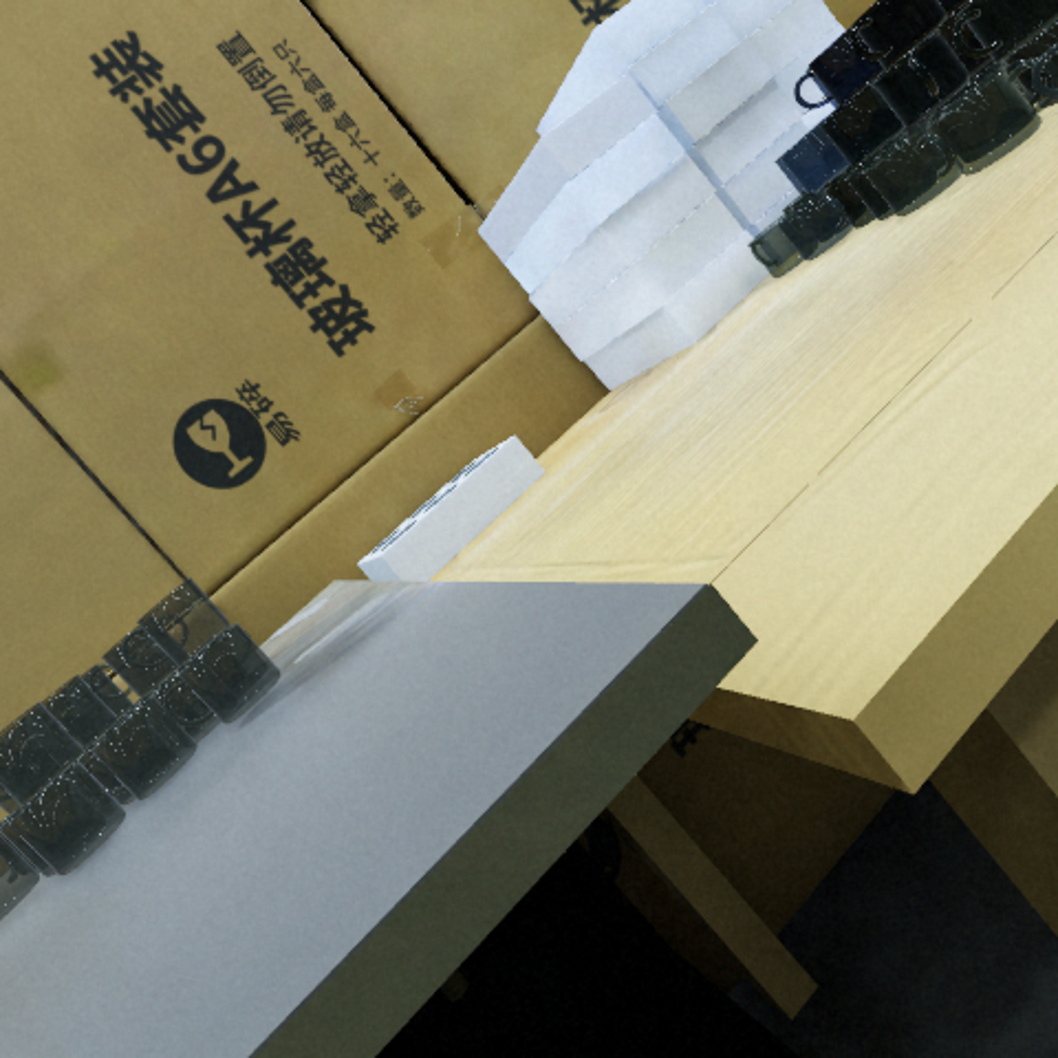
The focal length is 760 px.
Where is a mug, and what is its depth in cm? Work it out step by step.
Location: (78, 827)
Opposite edges: (42, 791), (99, 848)
Size in the image = √((99 − 42)² + (848 − 791)²) = 81 px
Actual size ≈ 5.1 cm
Depth = focal length × actual size ÷ size in the image = 760 × 5.1 ÷ 81 = 47.9 cm
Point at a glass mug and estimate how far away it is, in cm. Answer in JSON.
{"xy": [995, 16], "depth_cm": 56.8}
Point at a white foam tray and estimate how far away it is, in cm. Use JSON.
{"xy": [415, 565], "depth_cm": 83.0}
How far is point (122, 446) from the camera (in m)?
0.951
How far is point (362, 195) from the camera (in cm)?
104.3
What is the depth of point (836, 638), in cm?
21.8
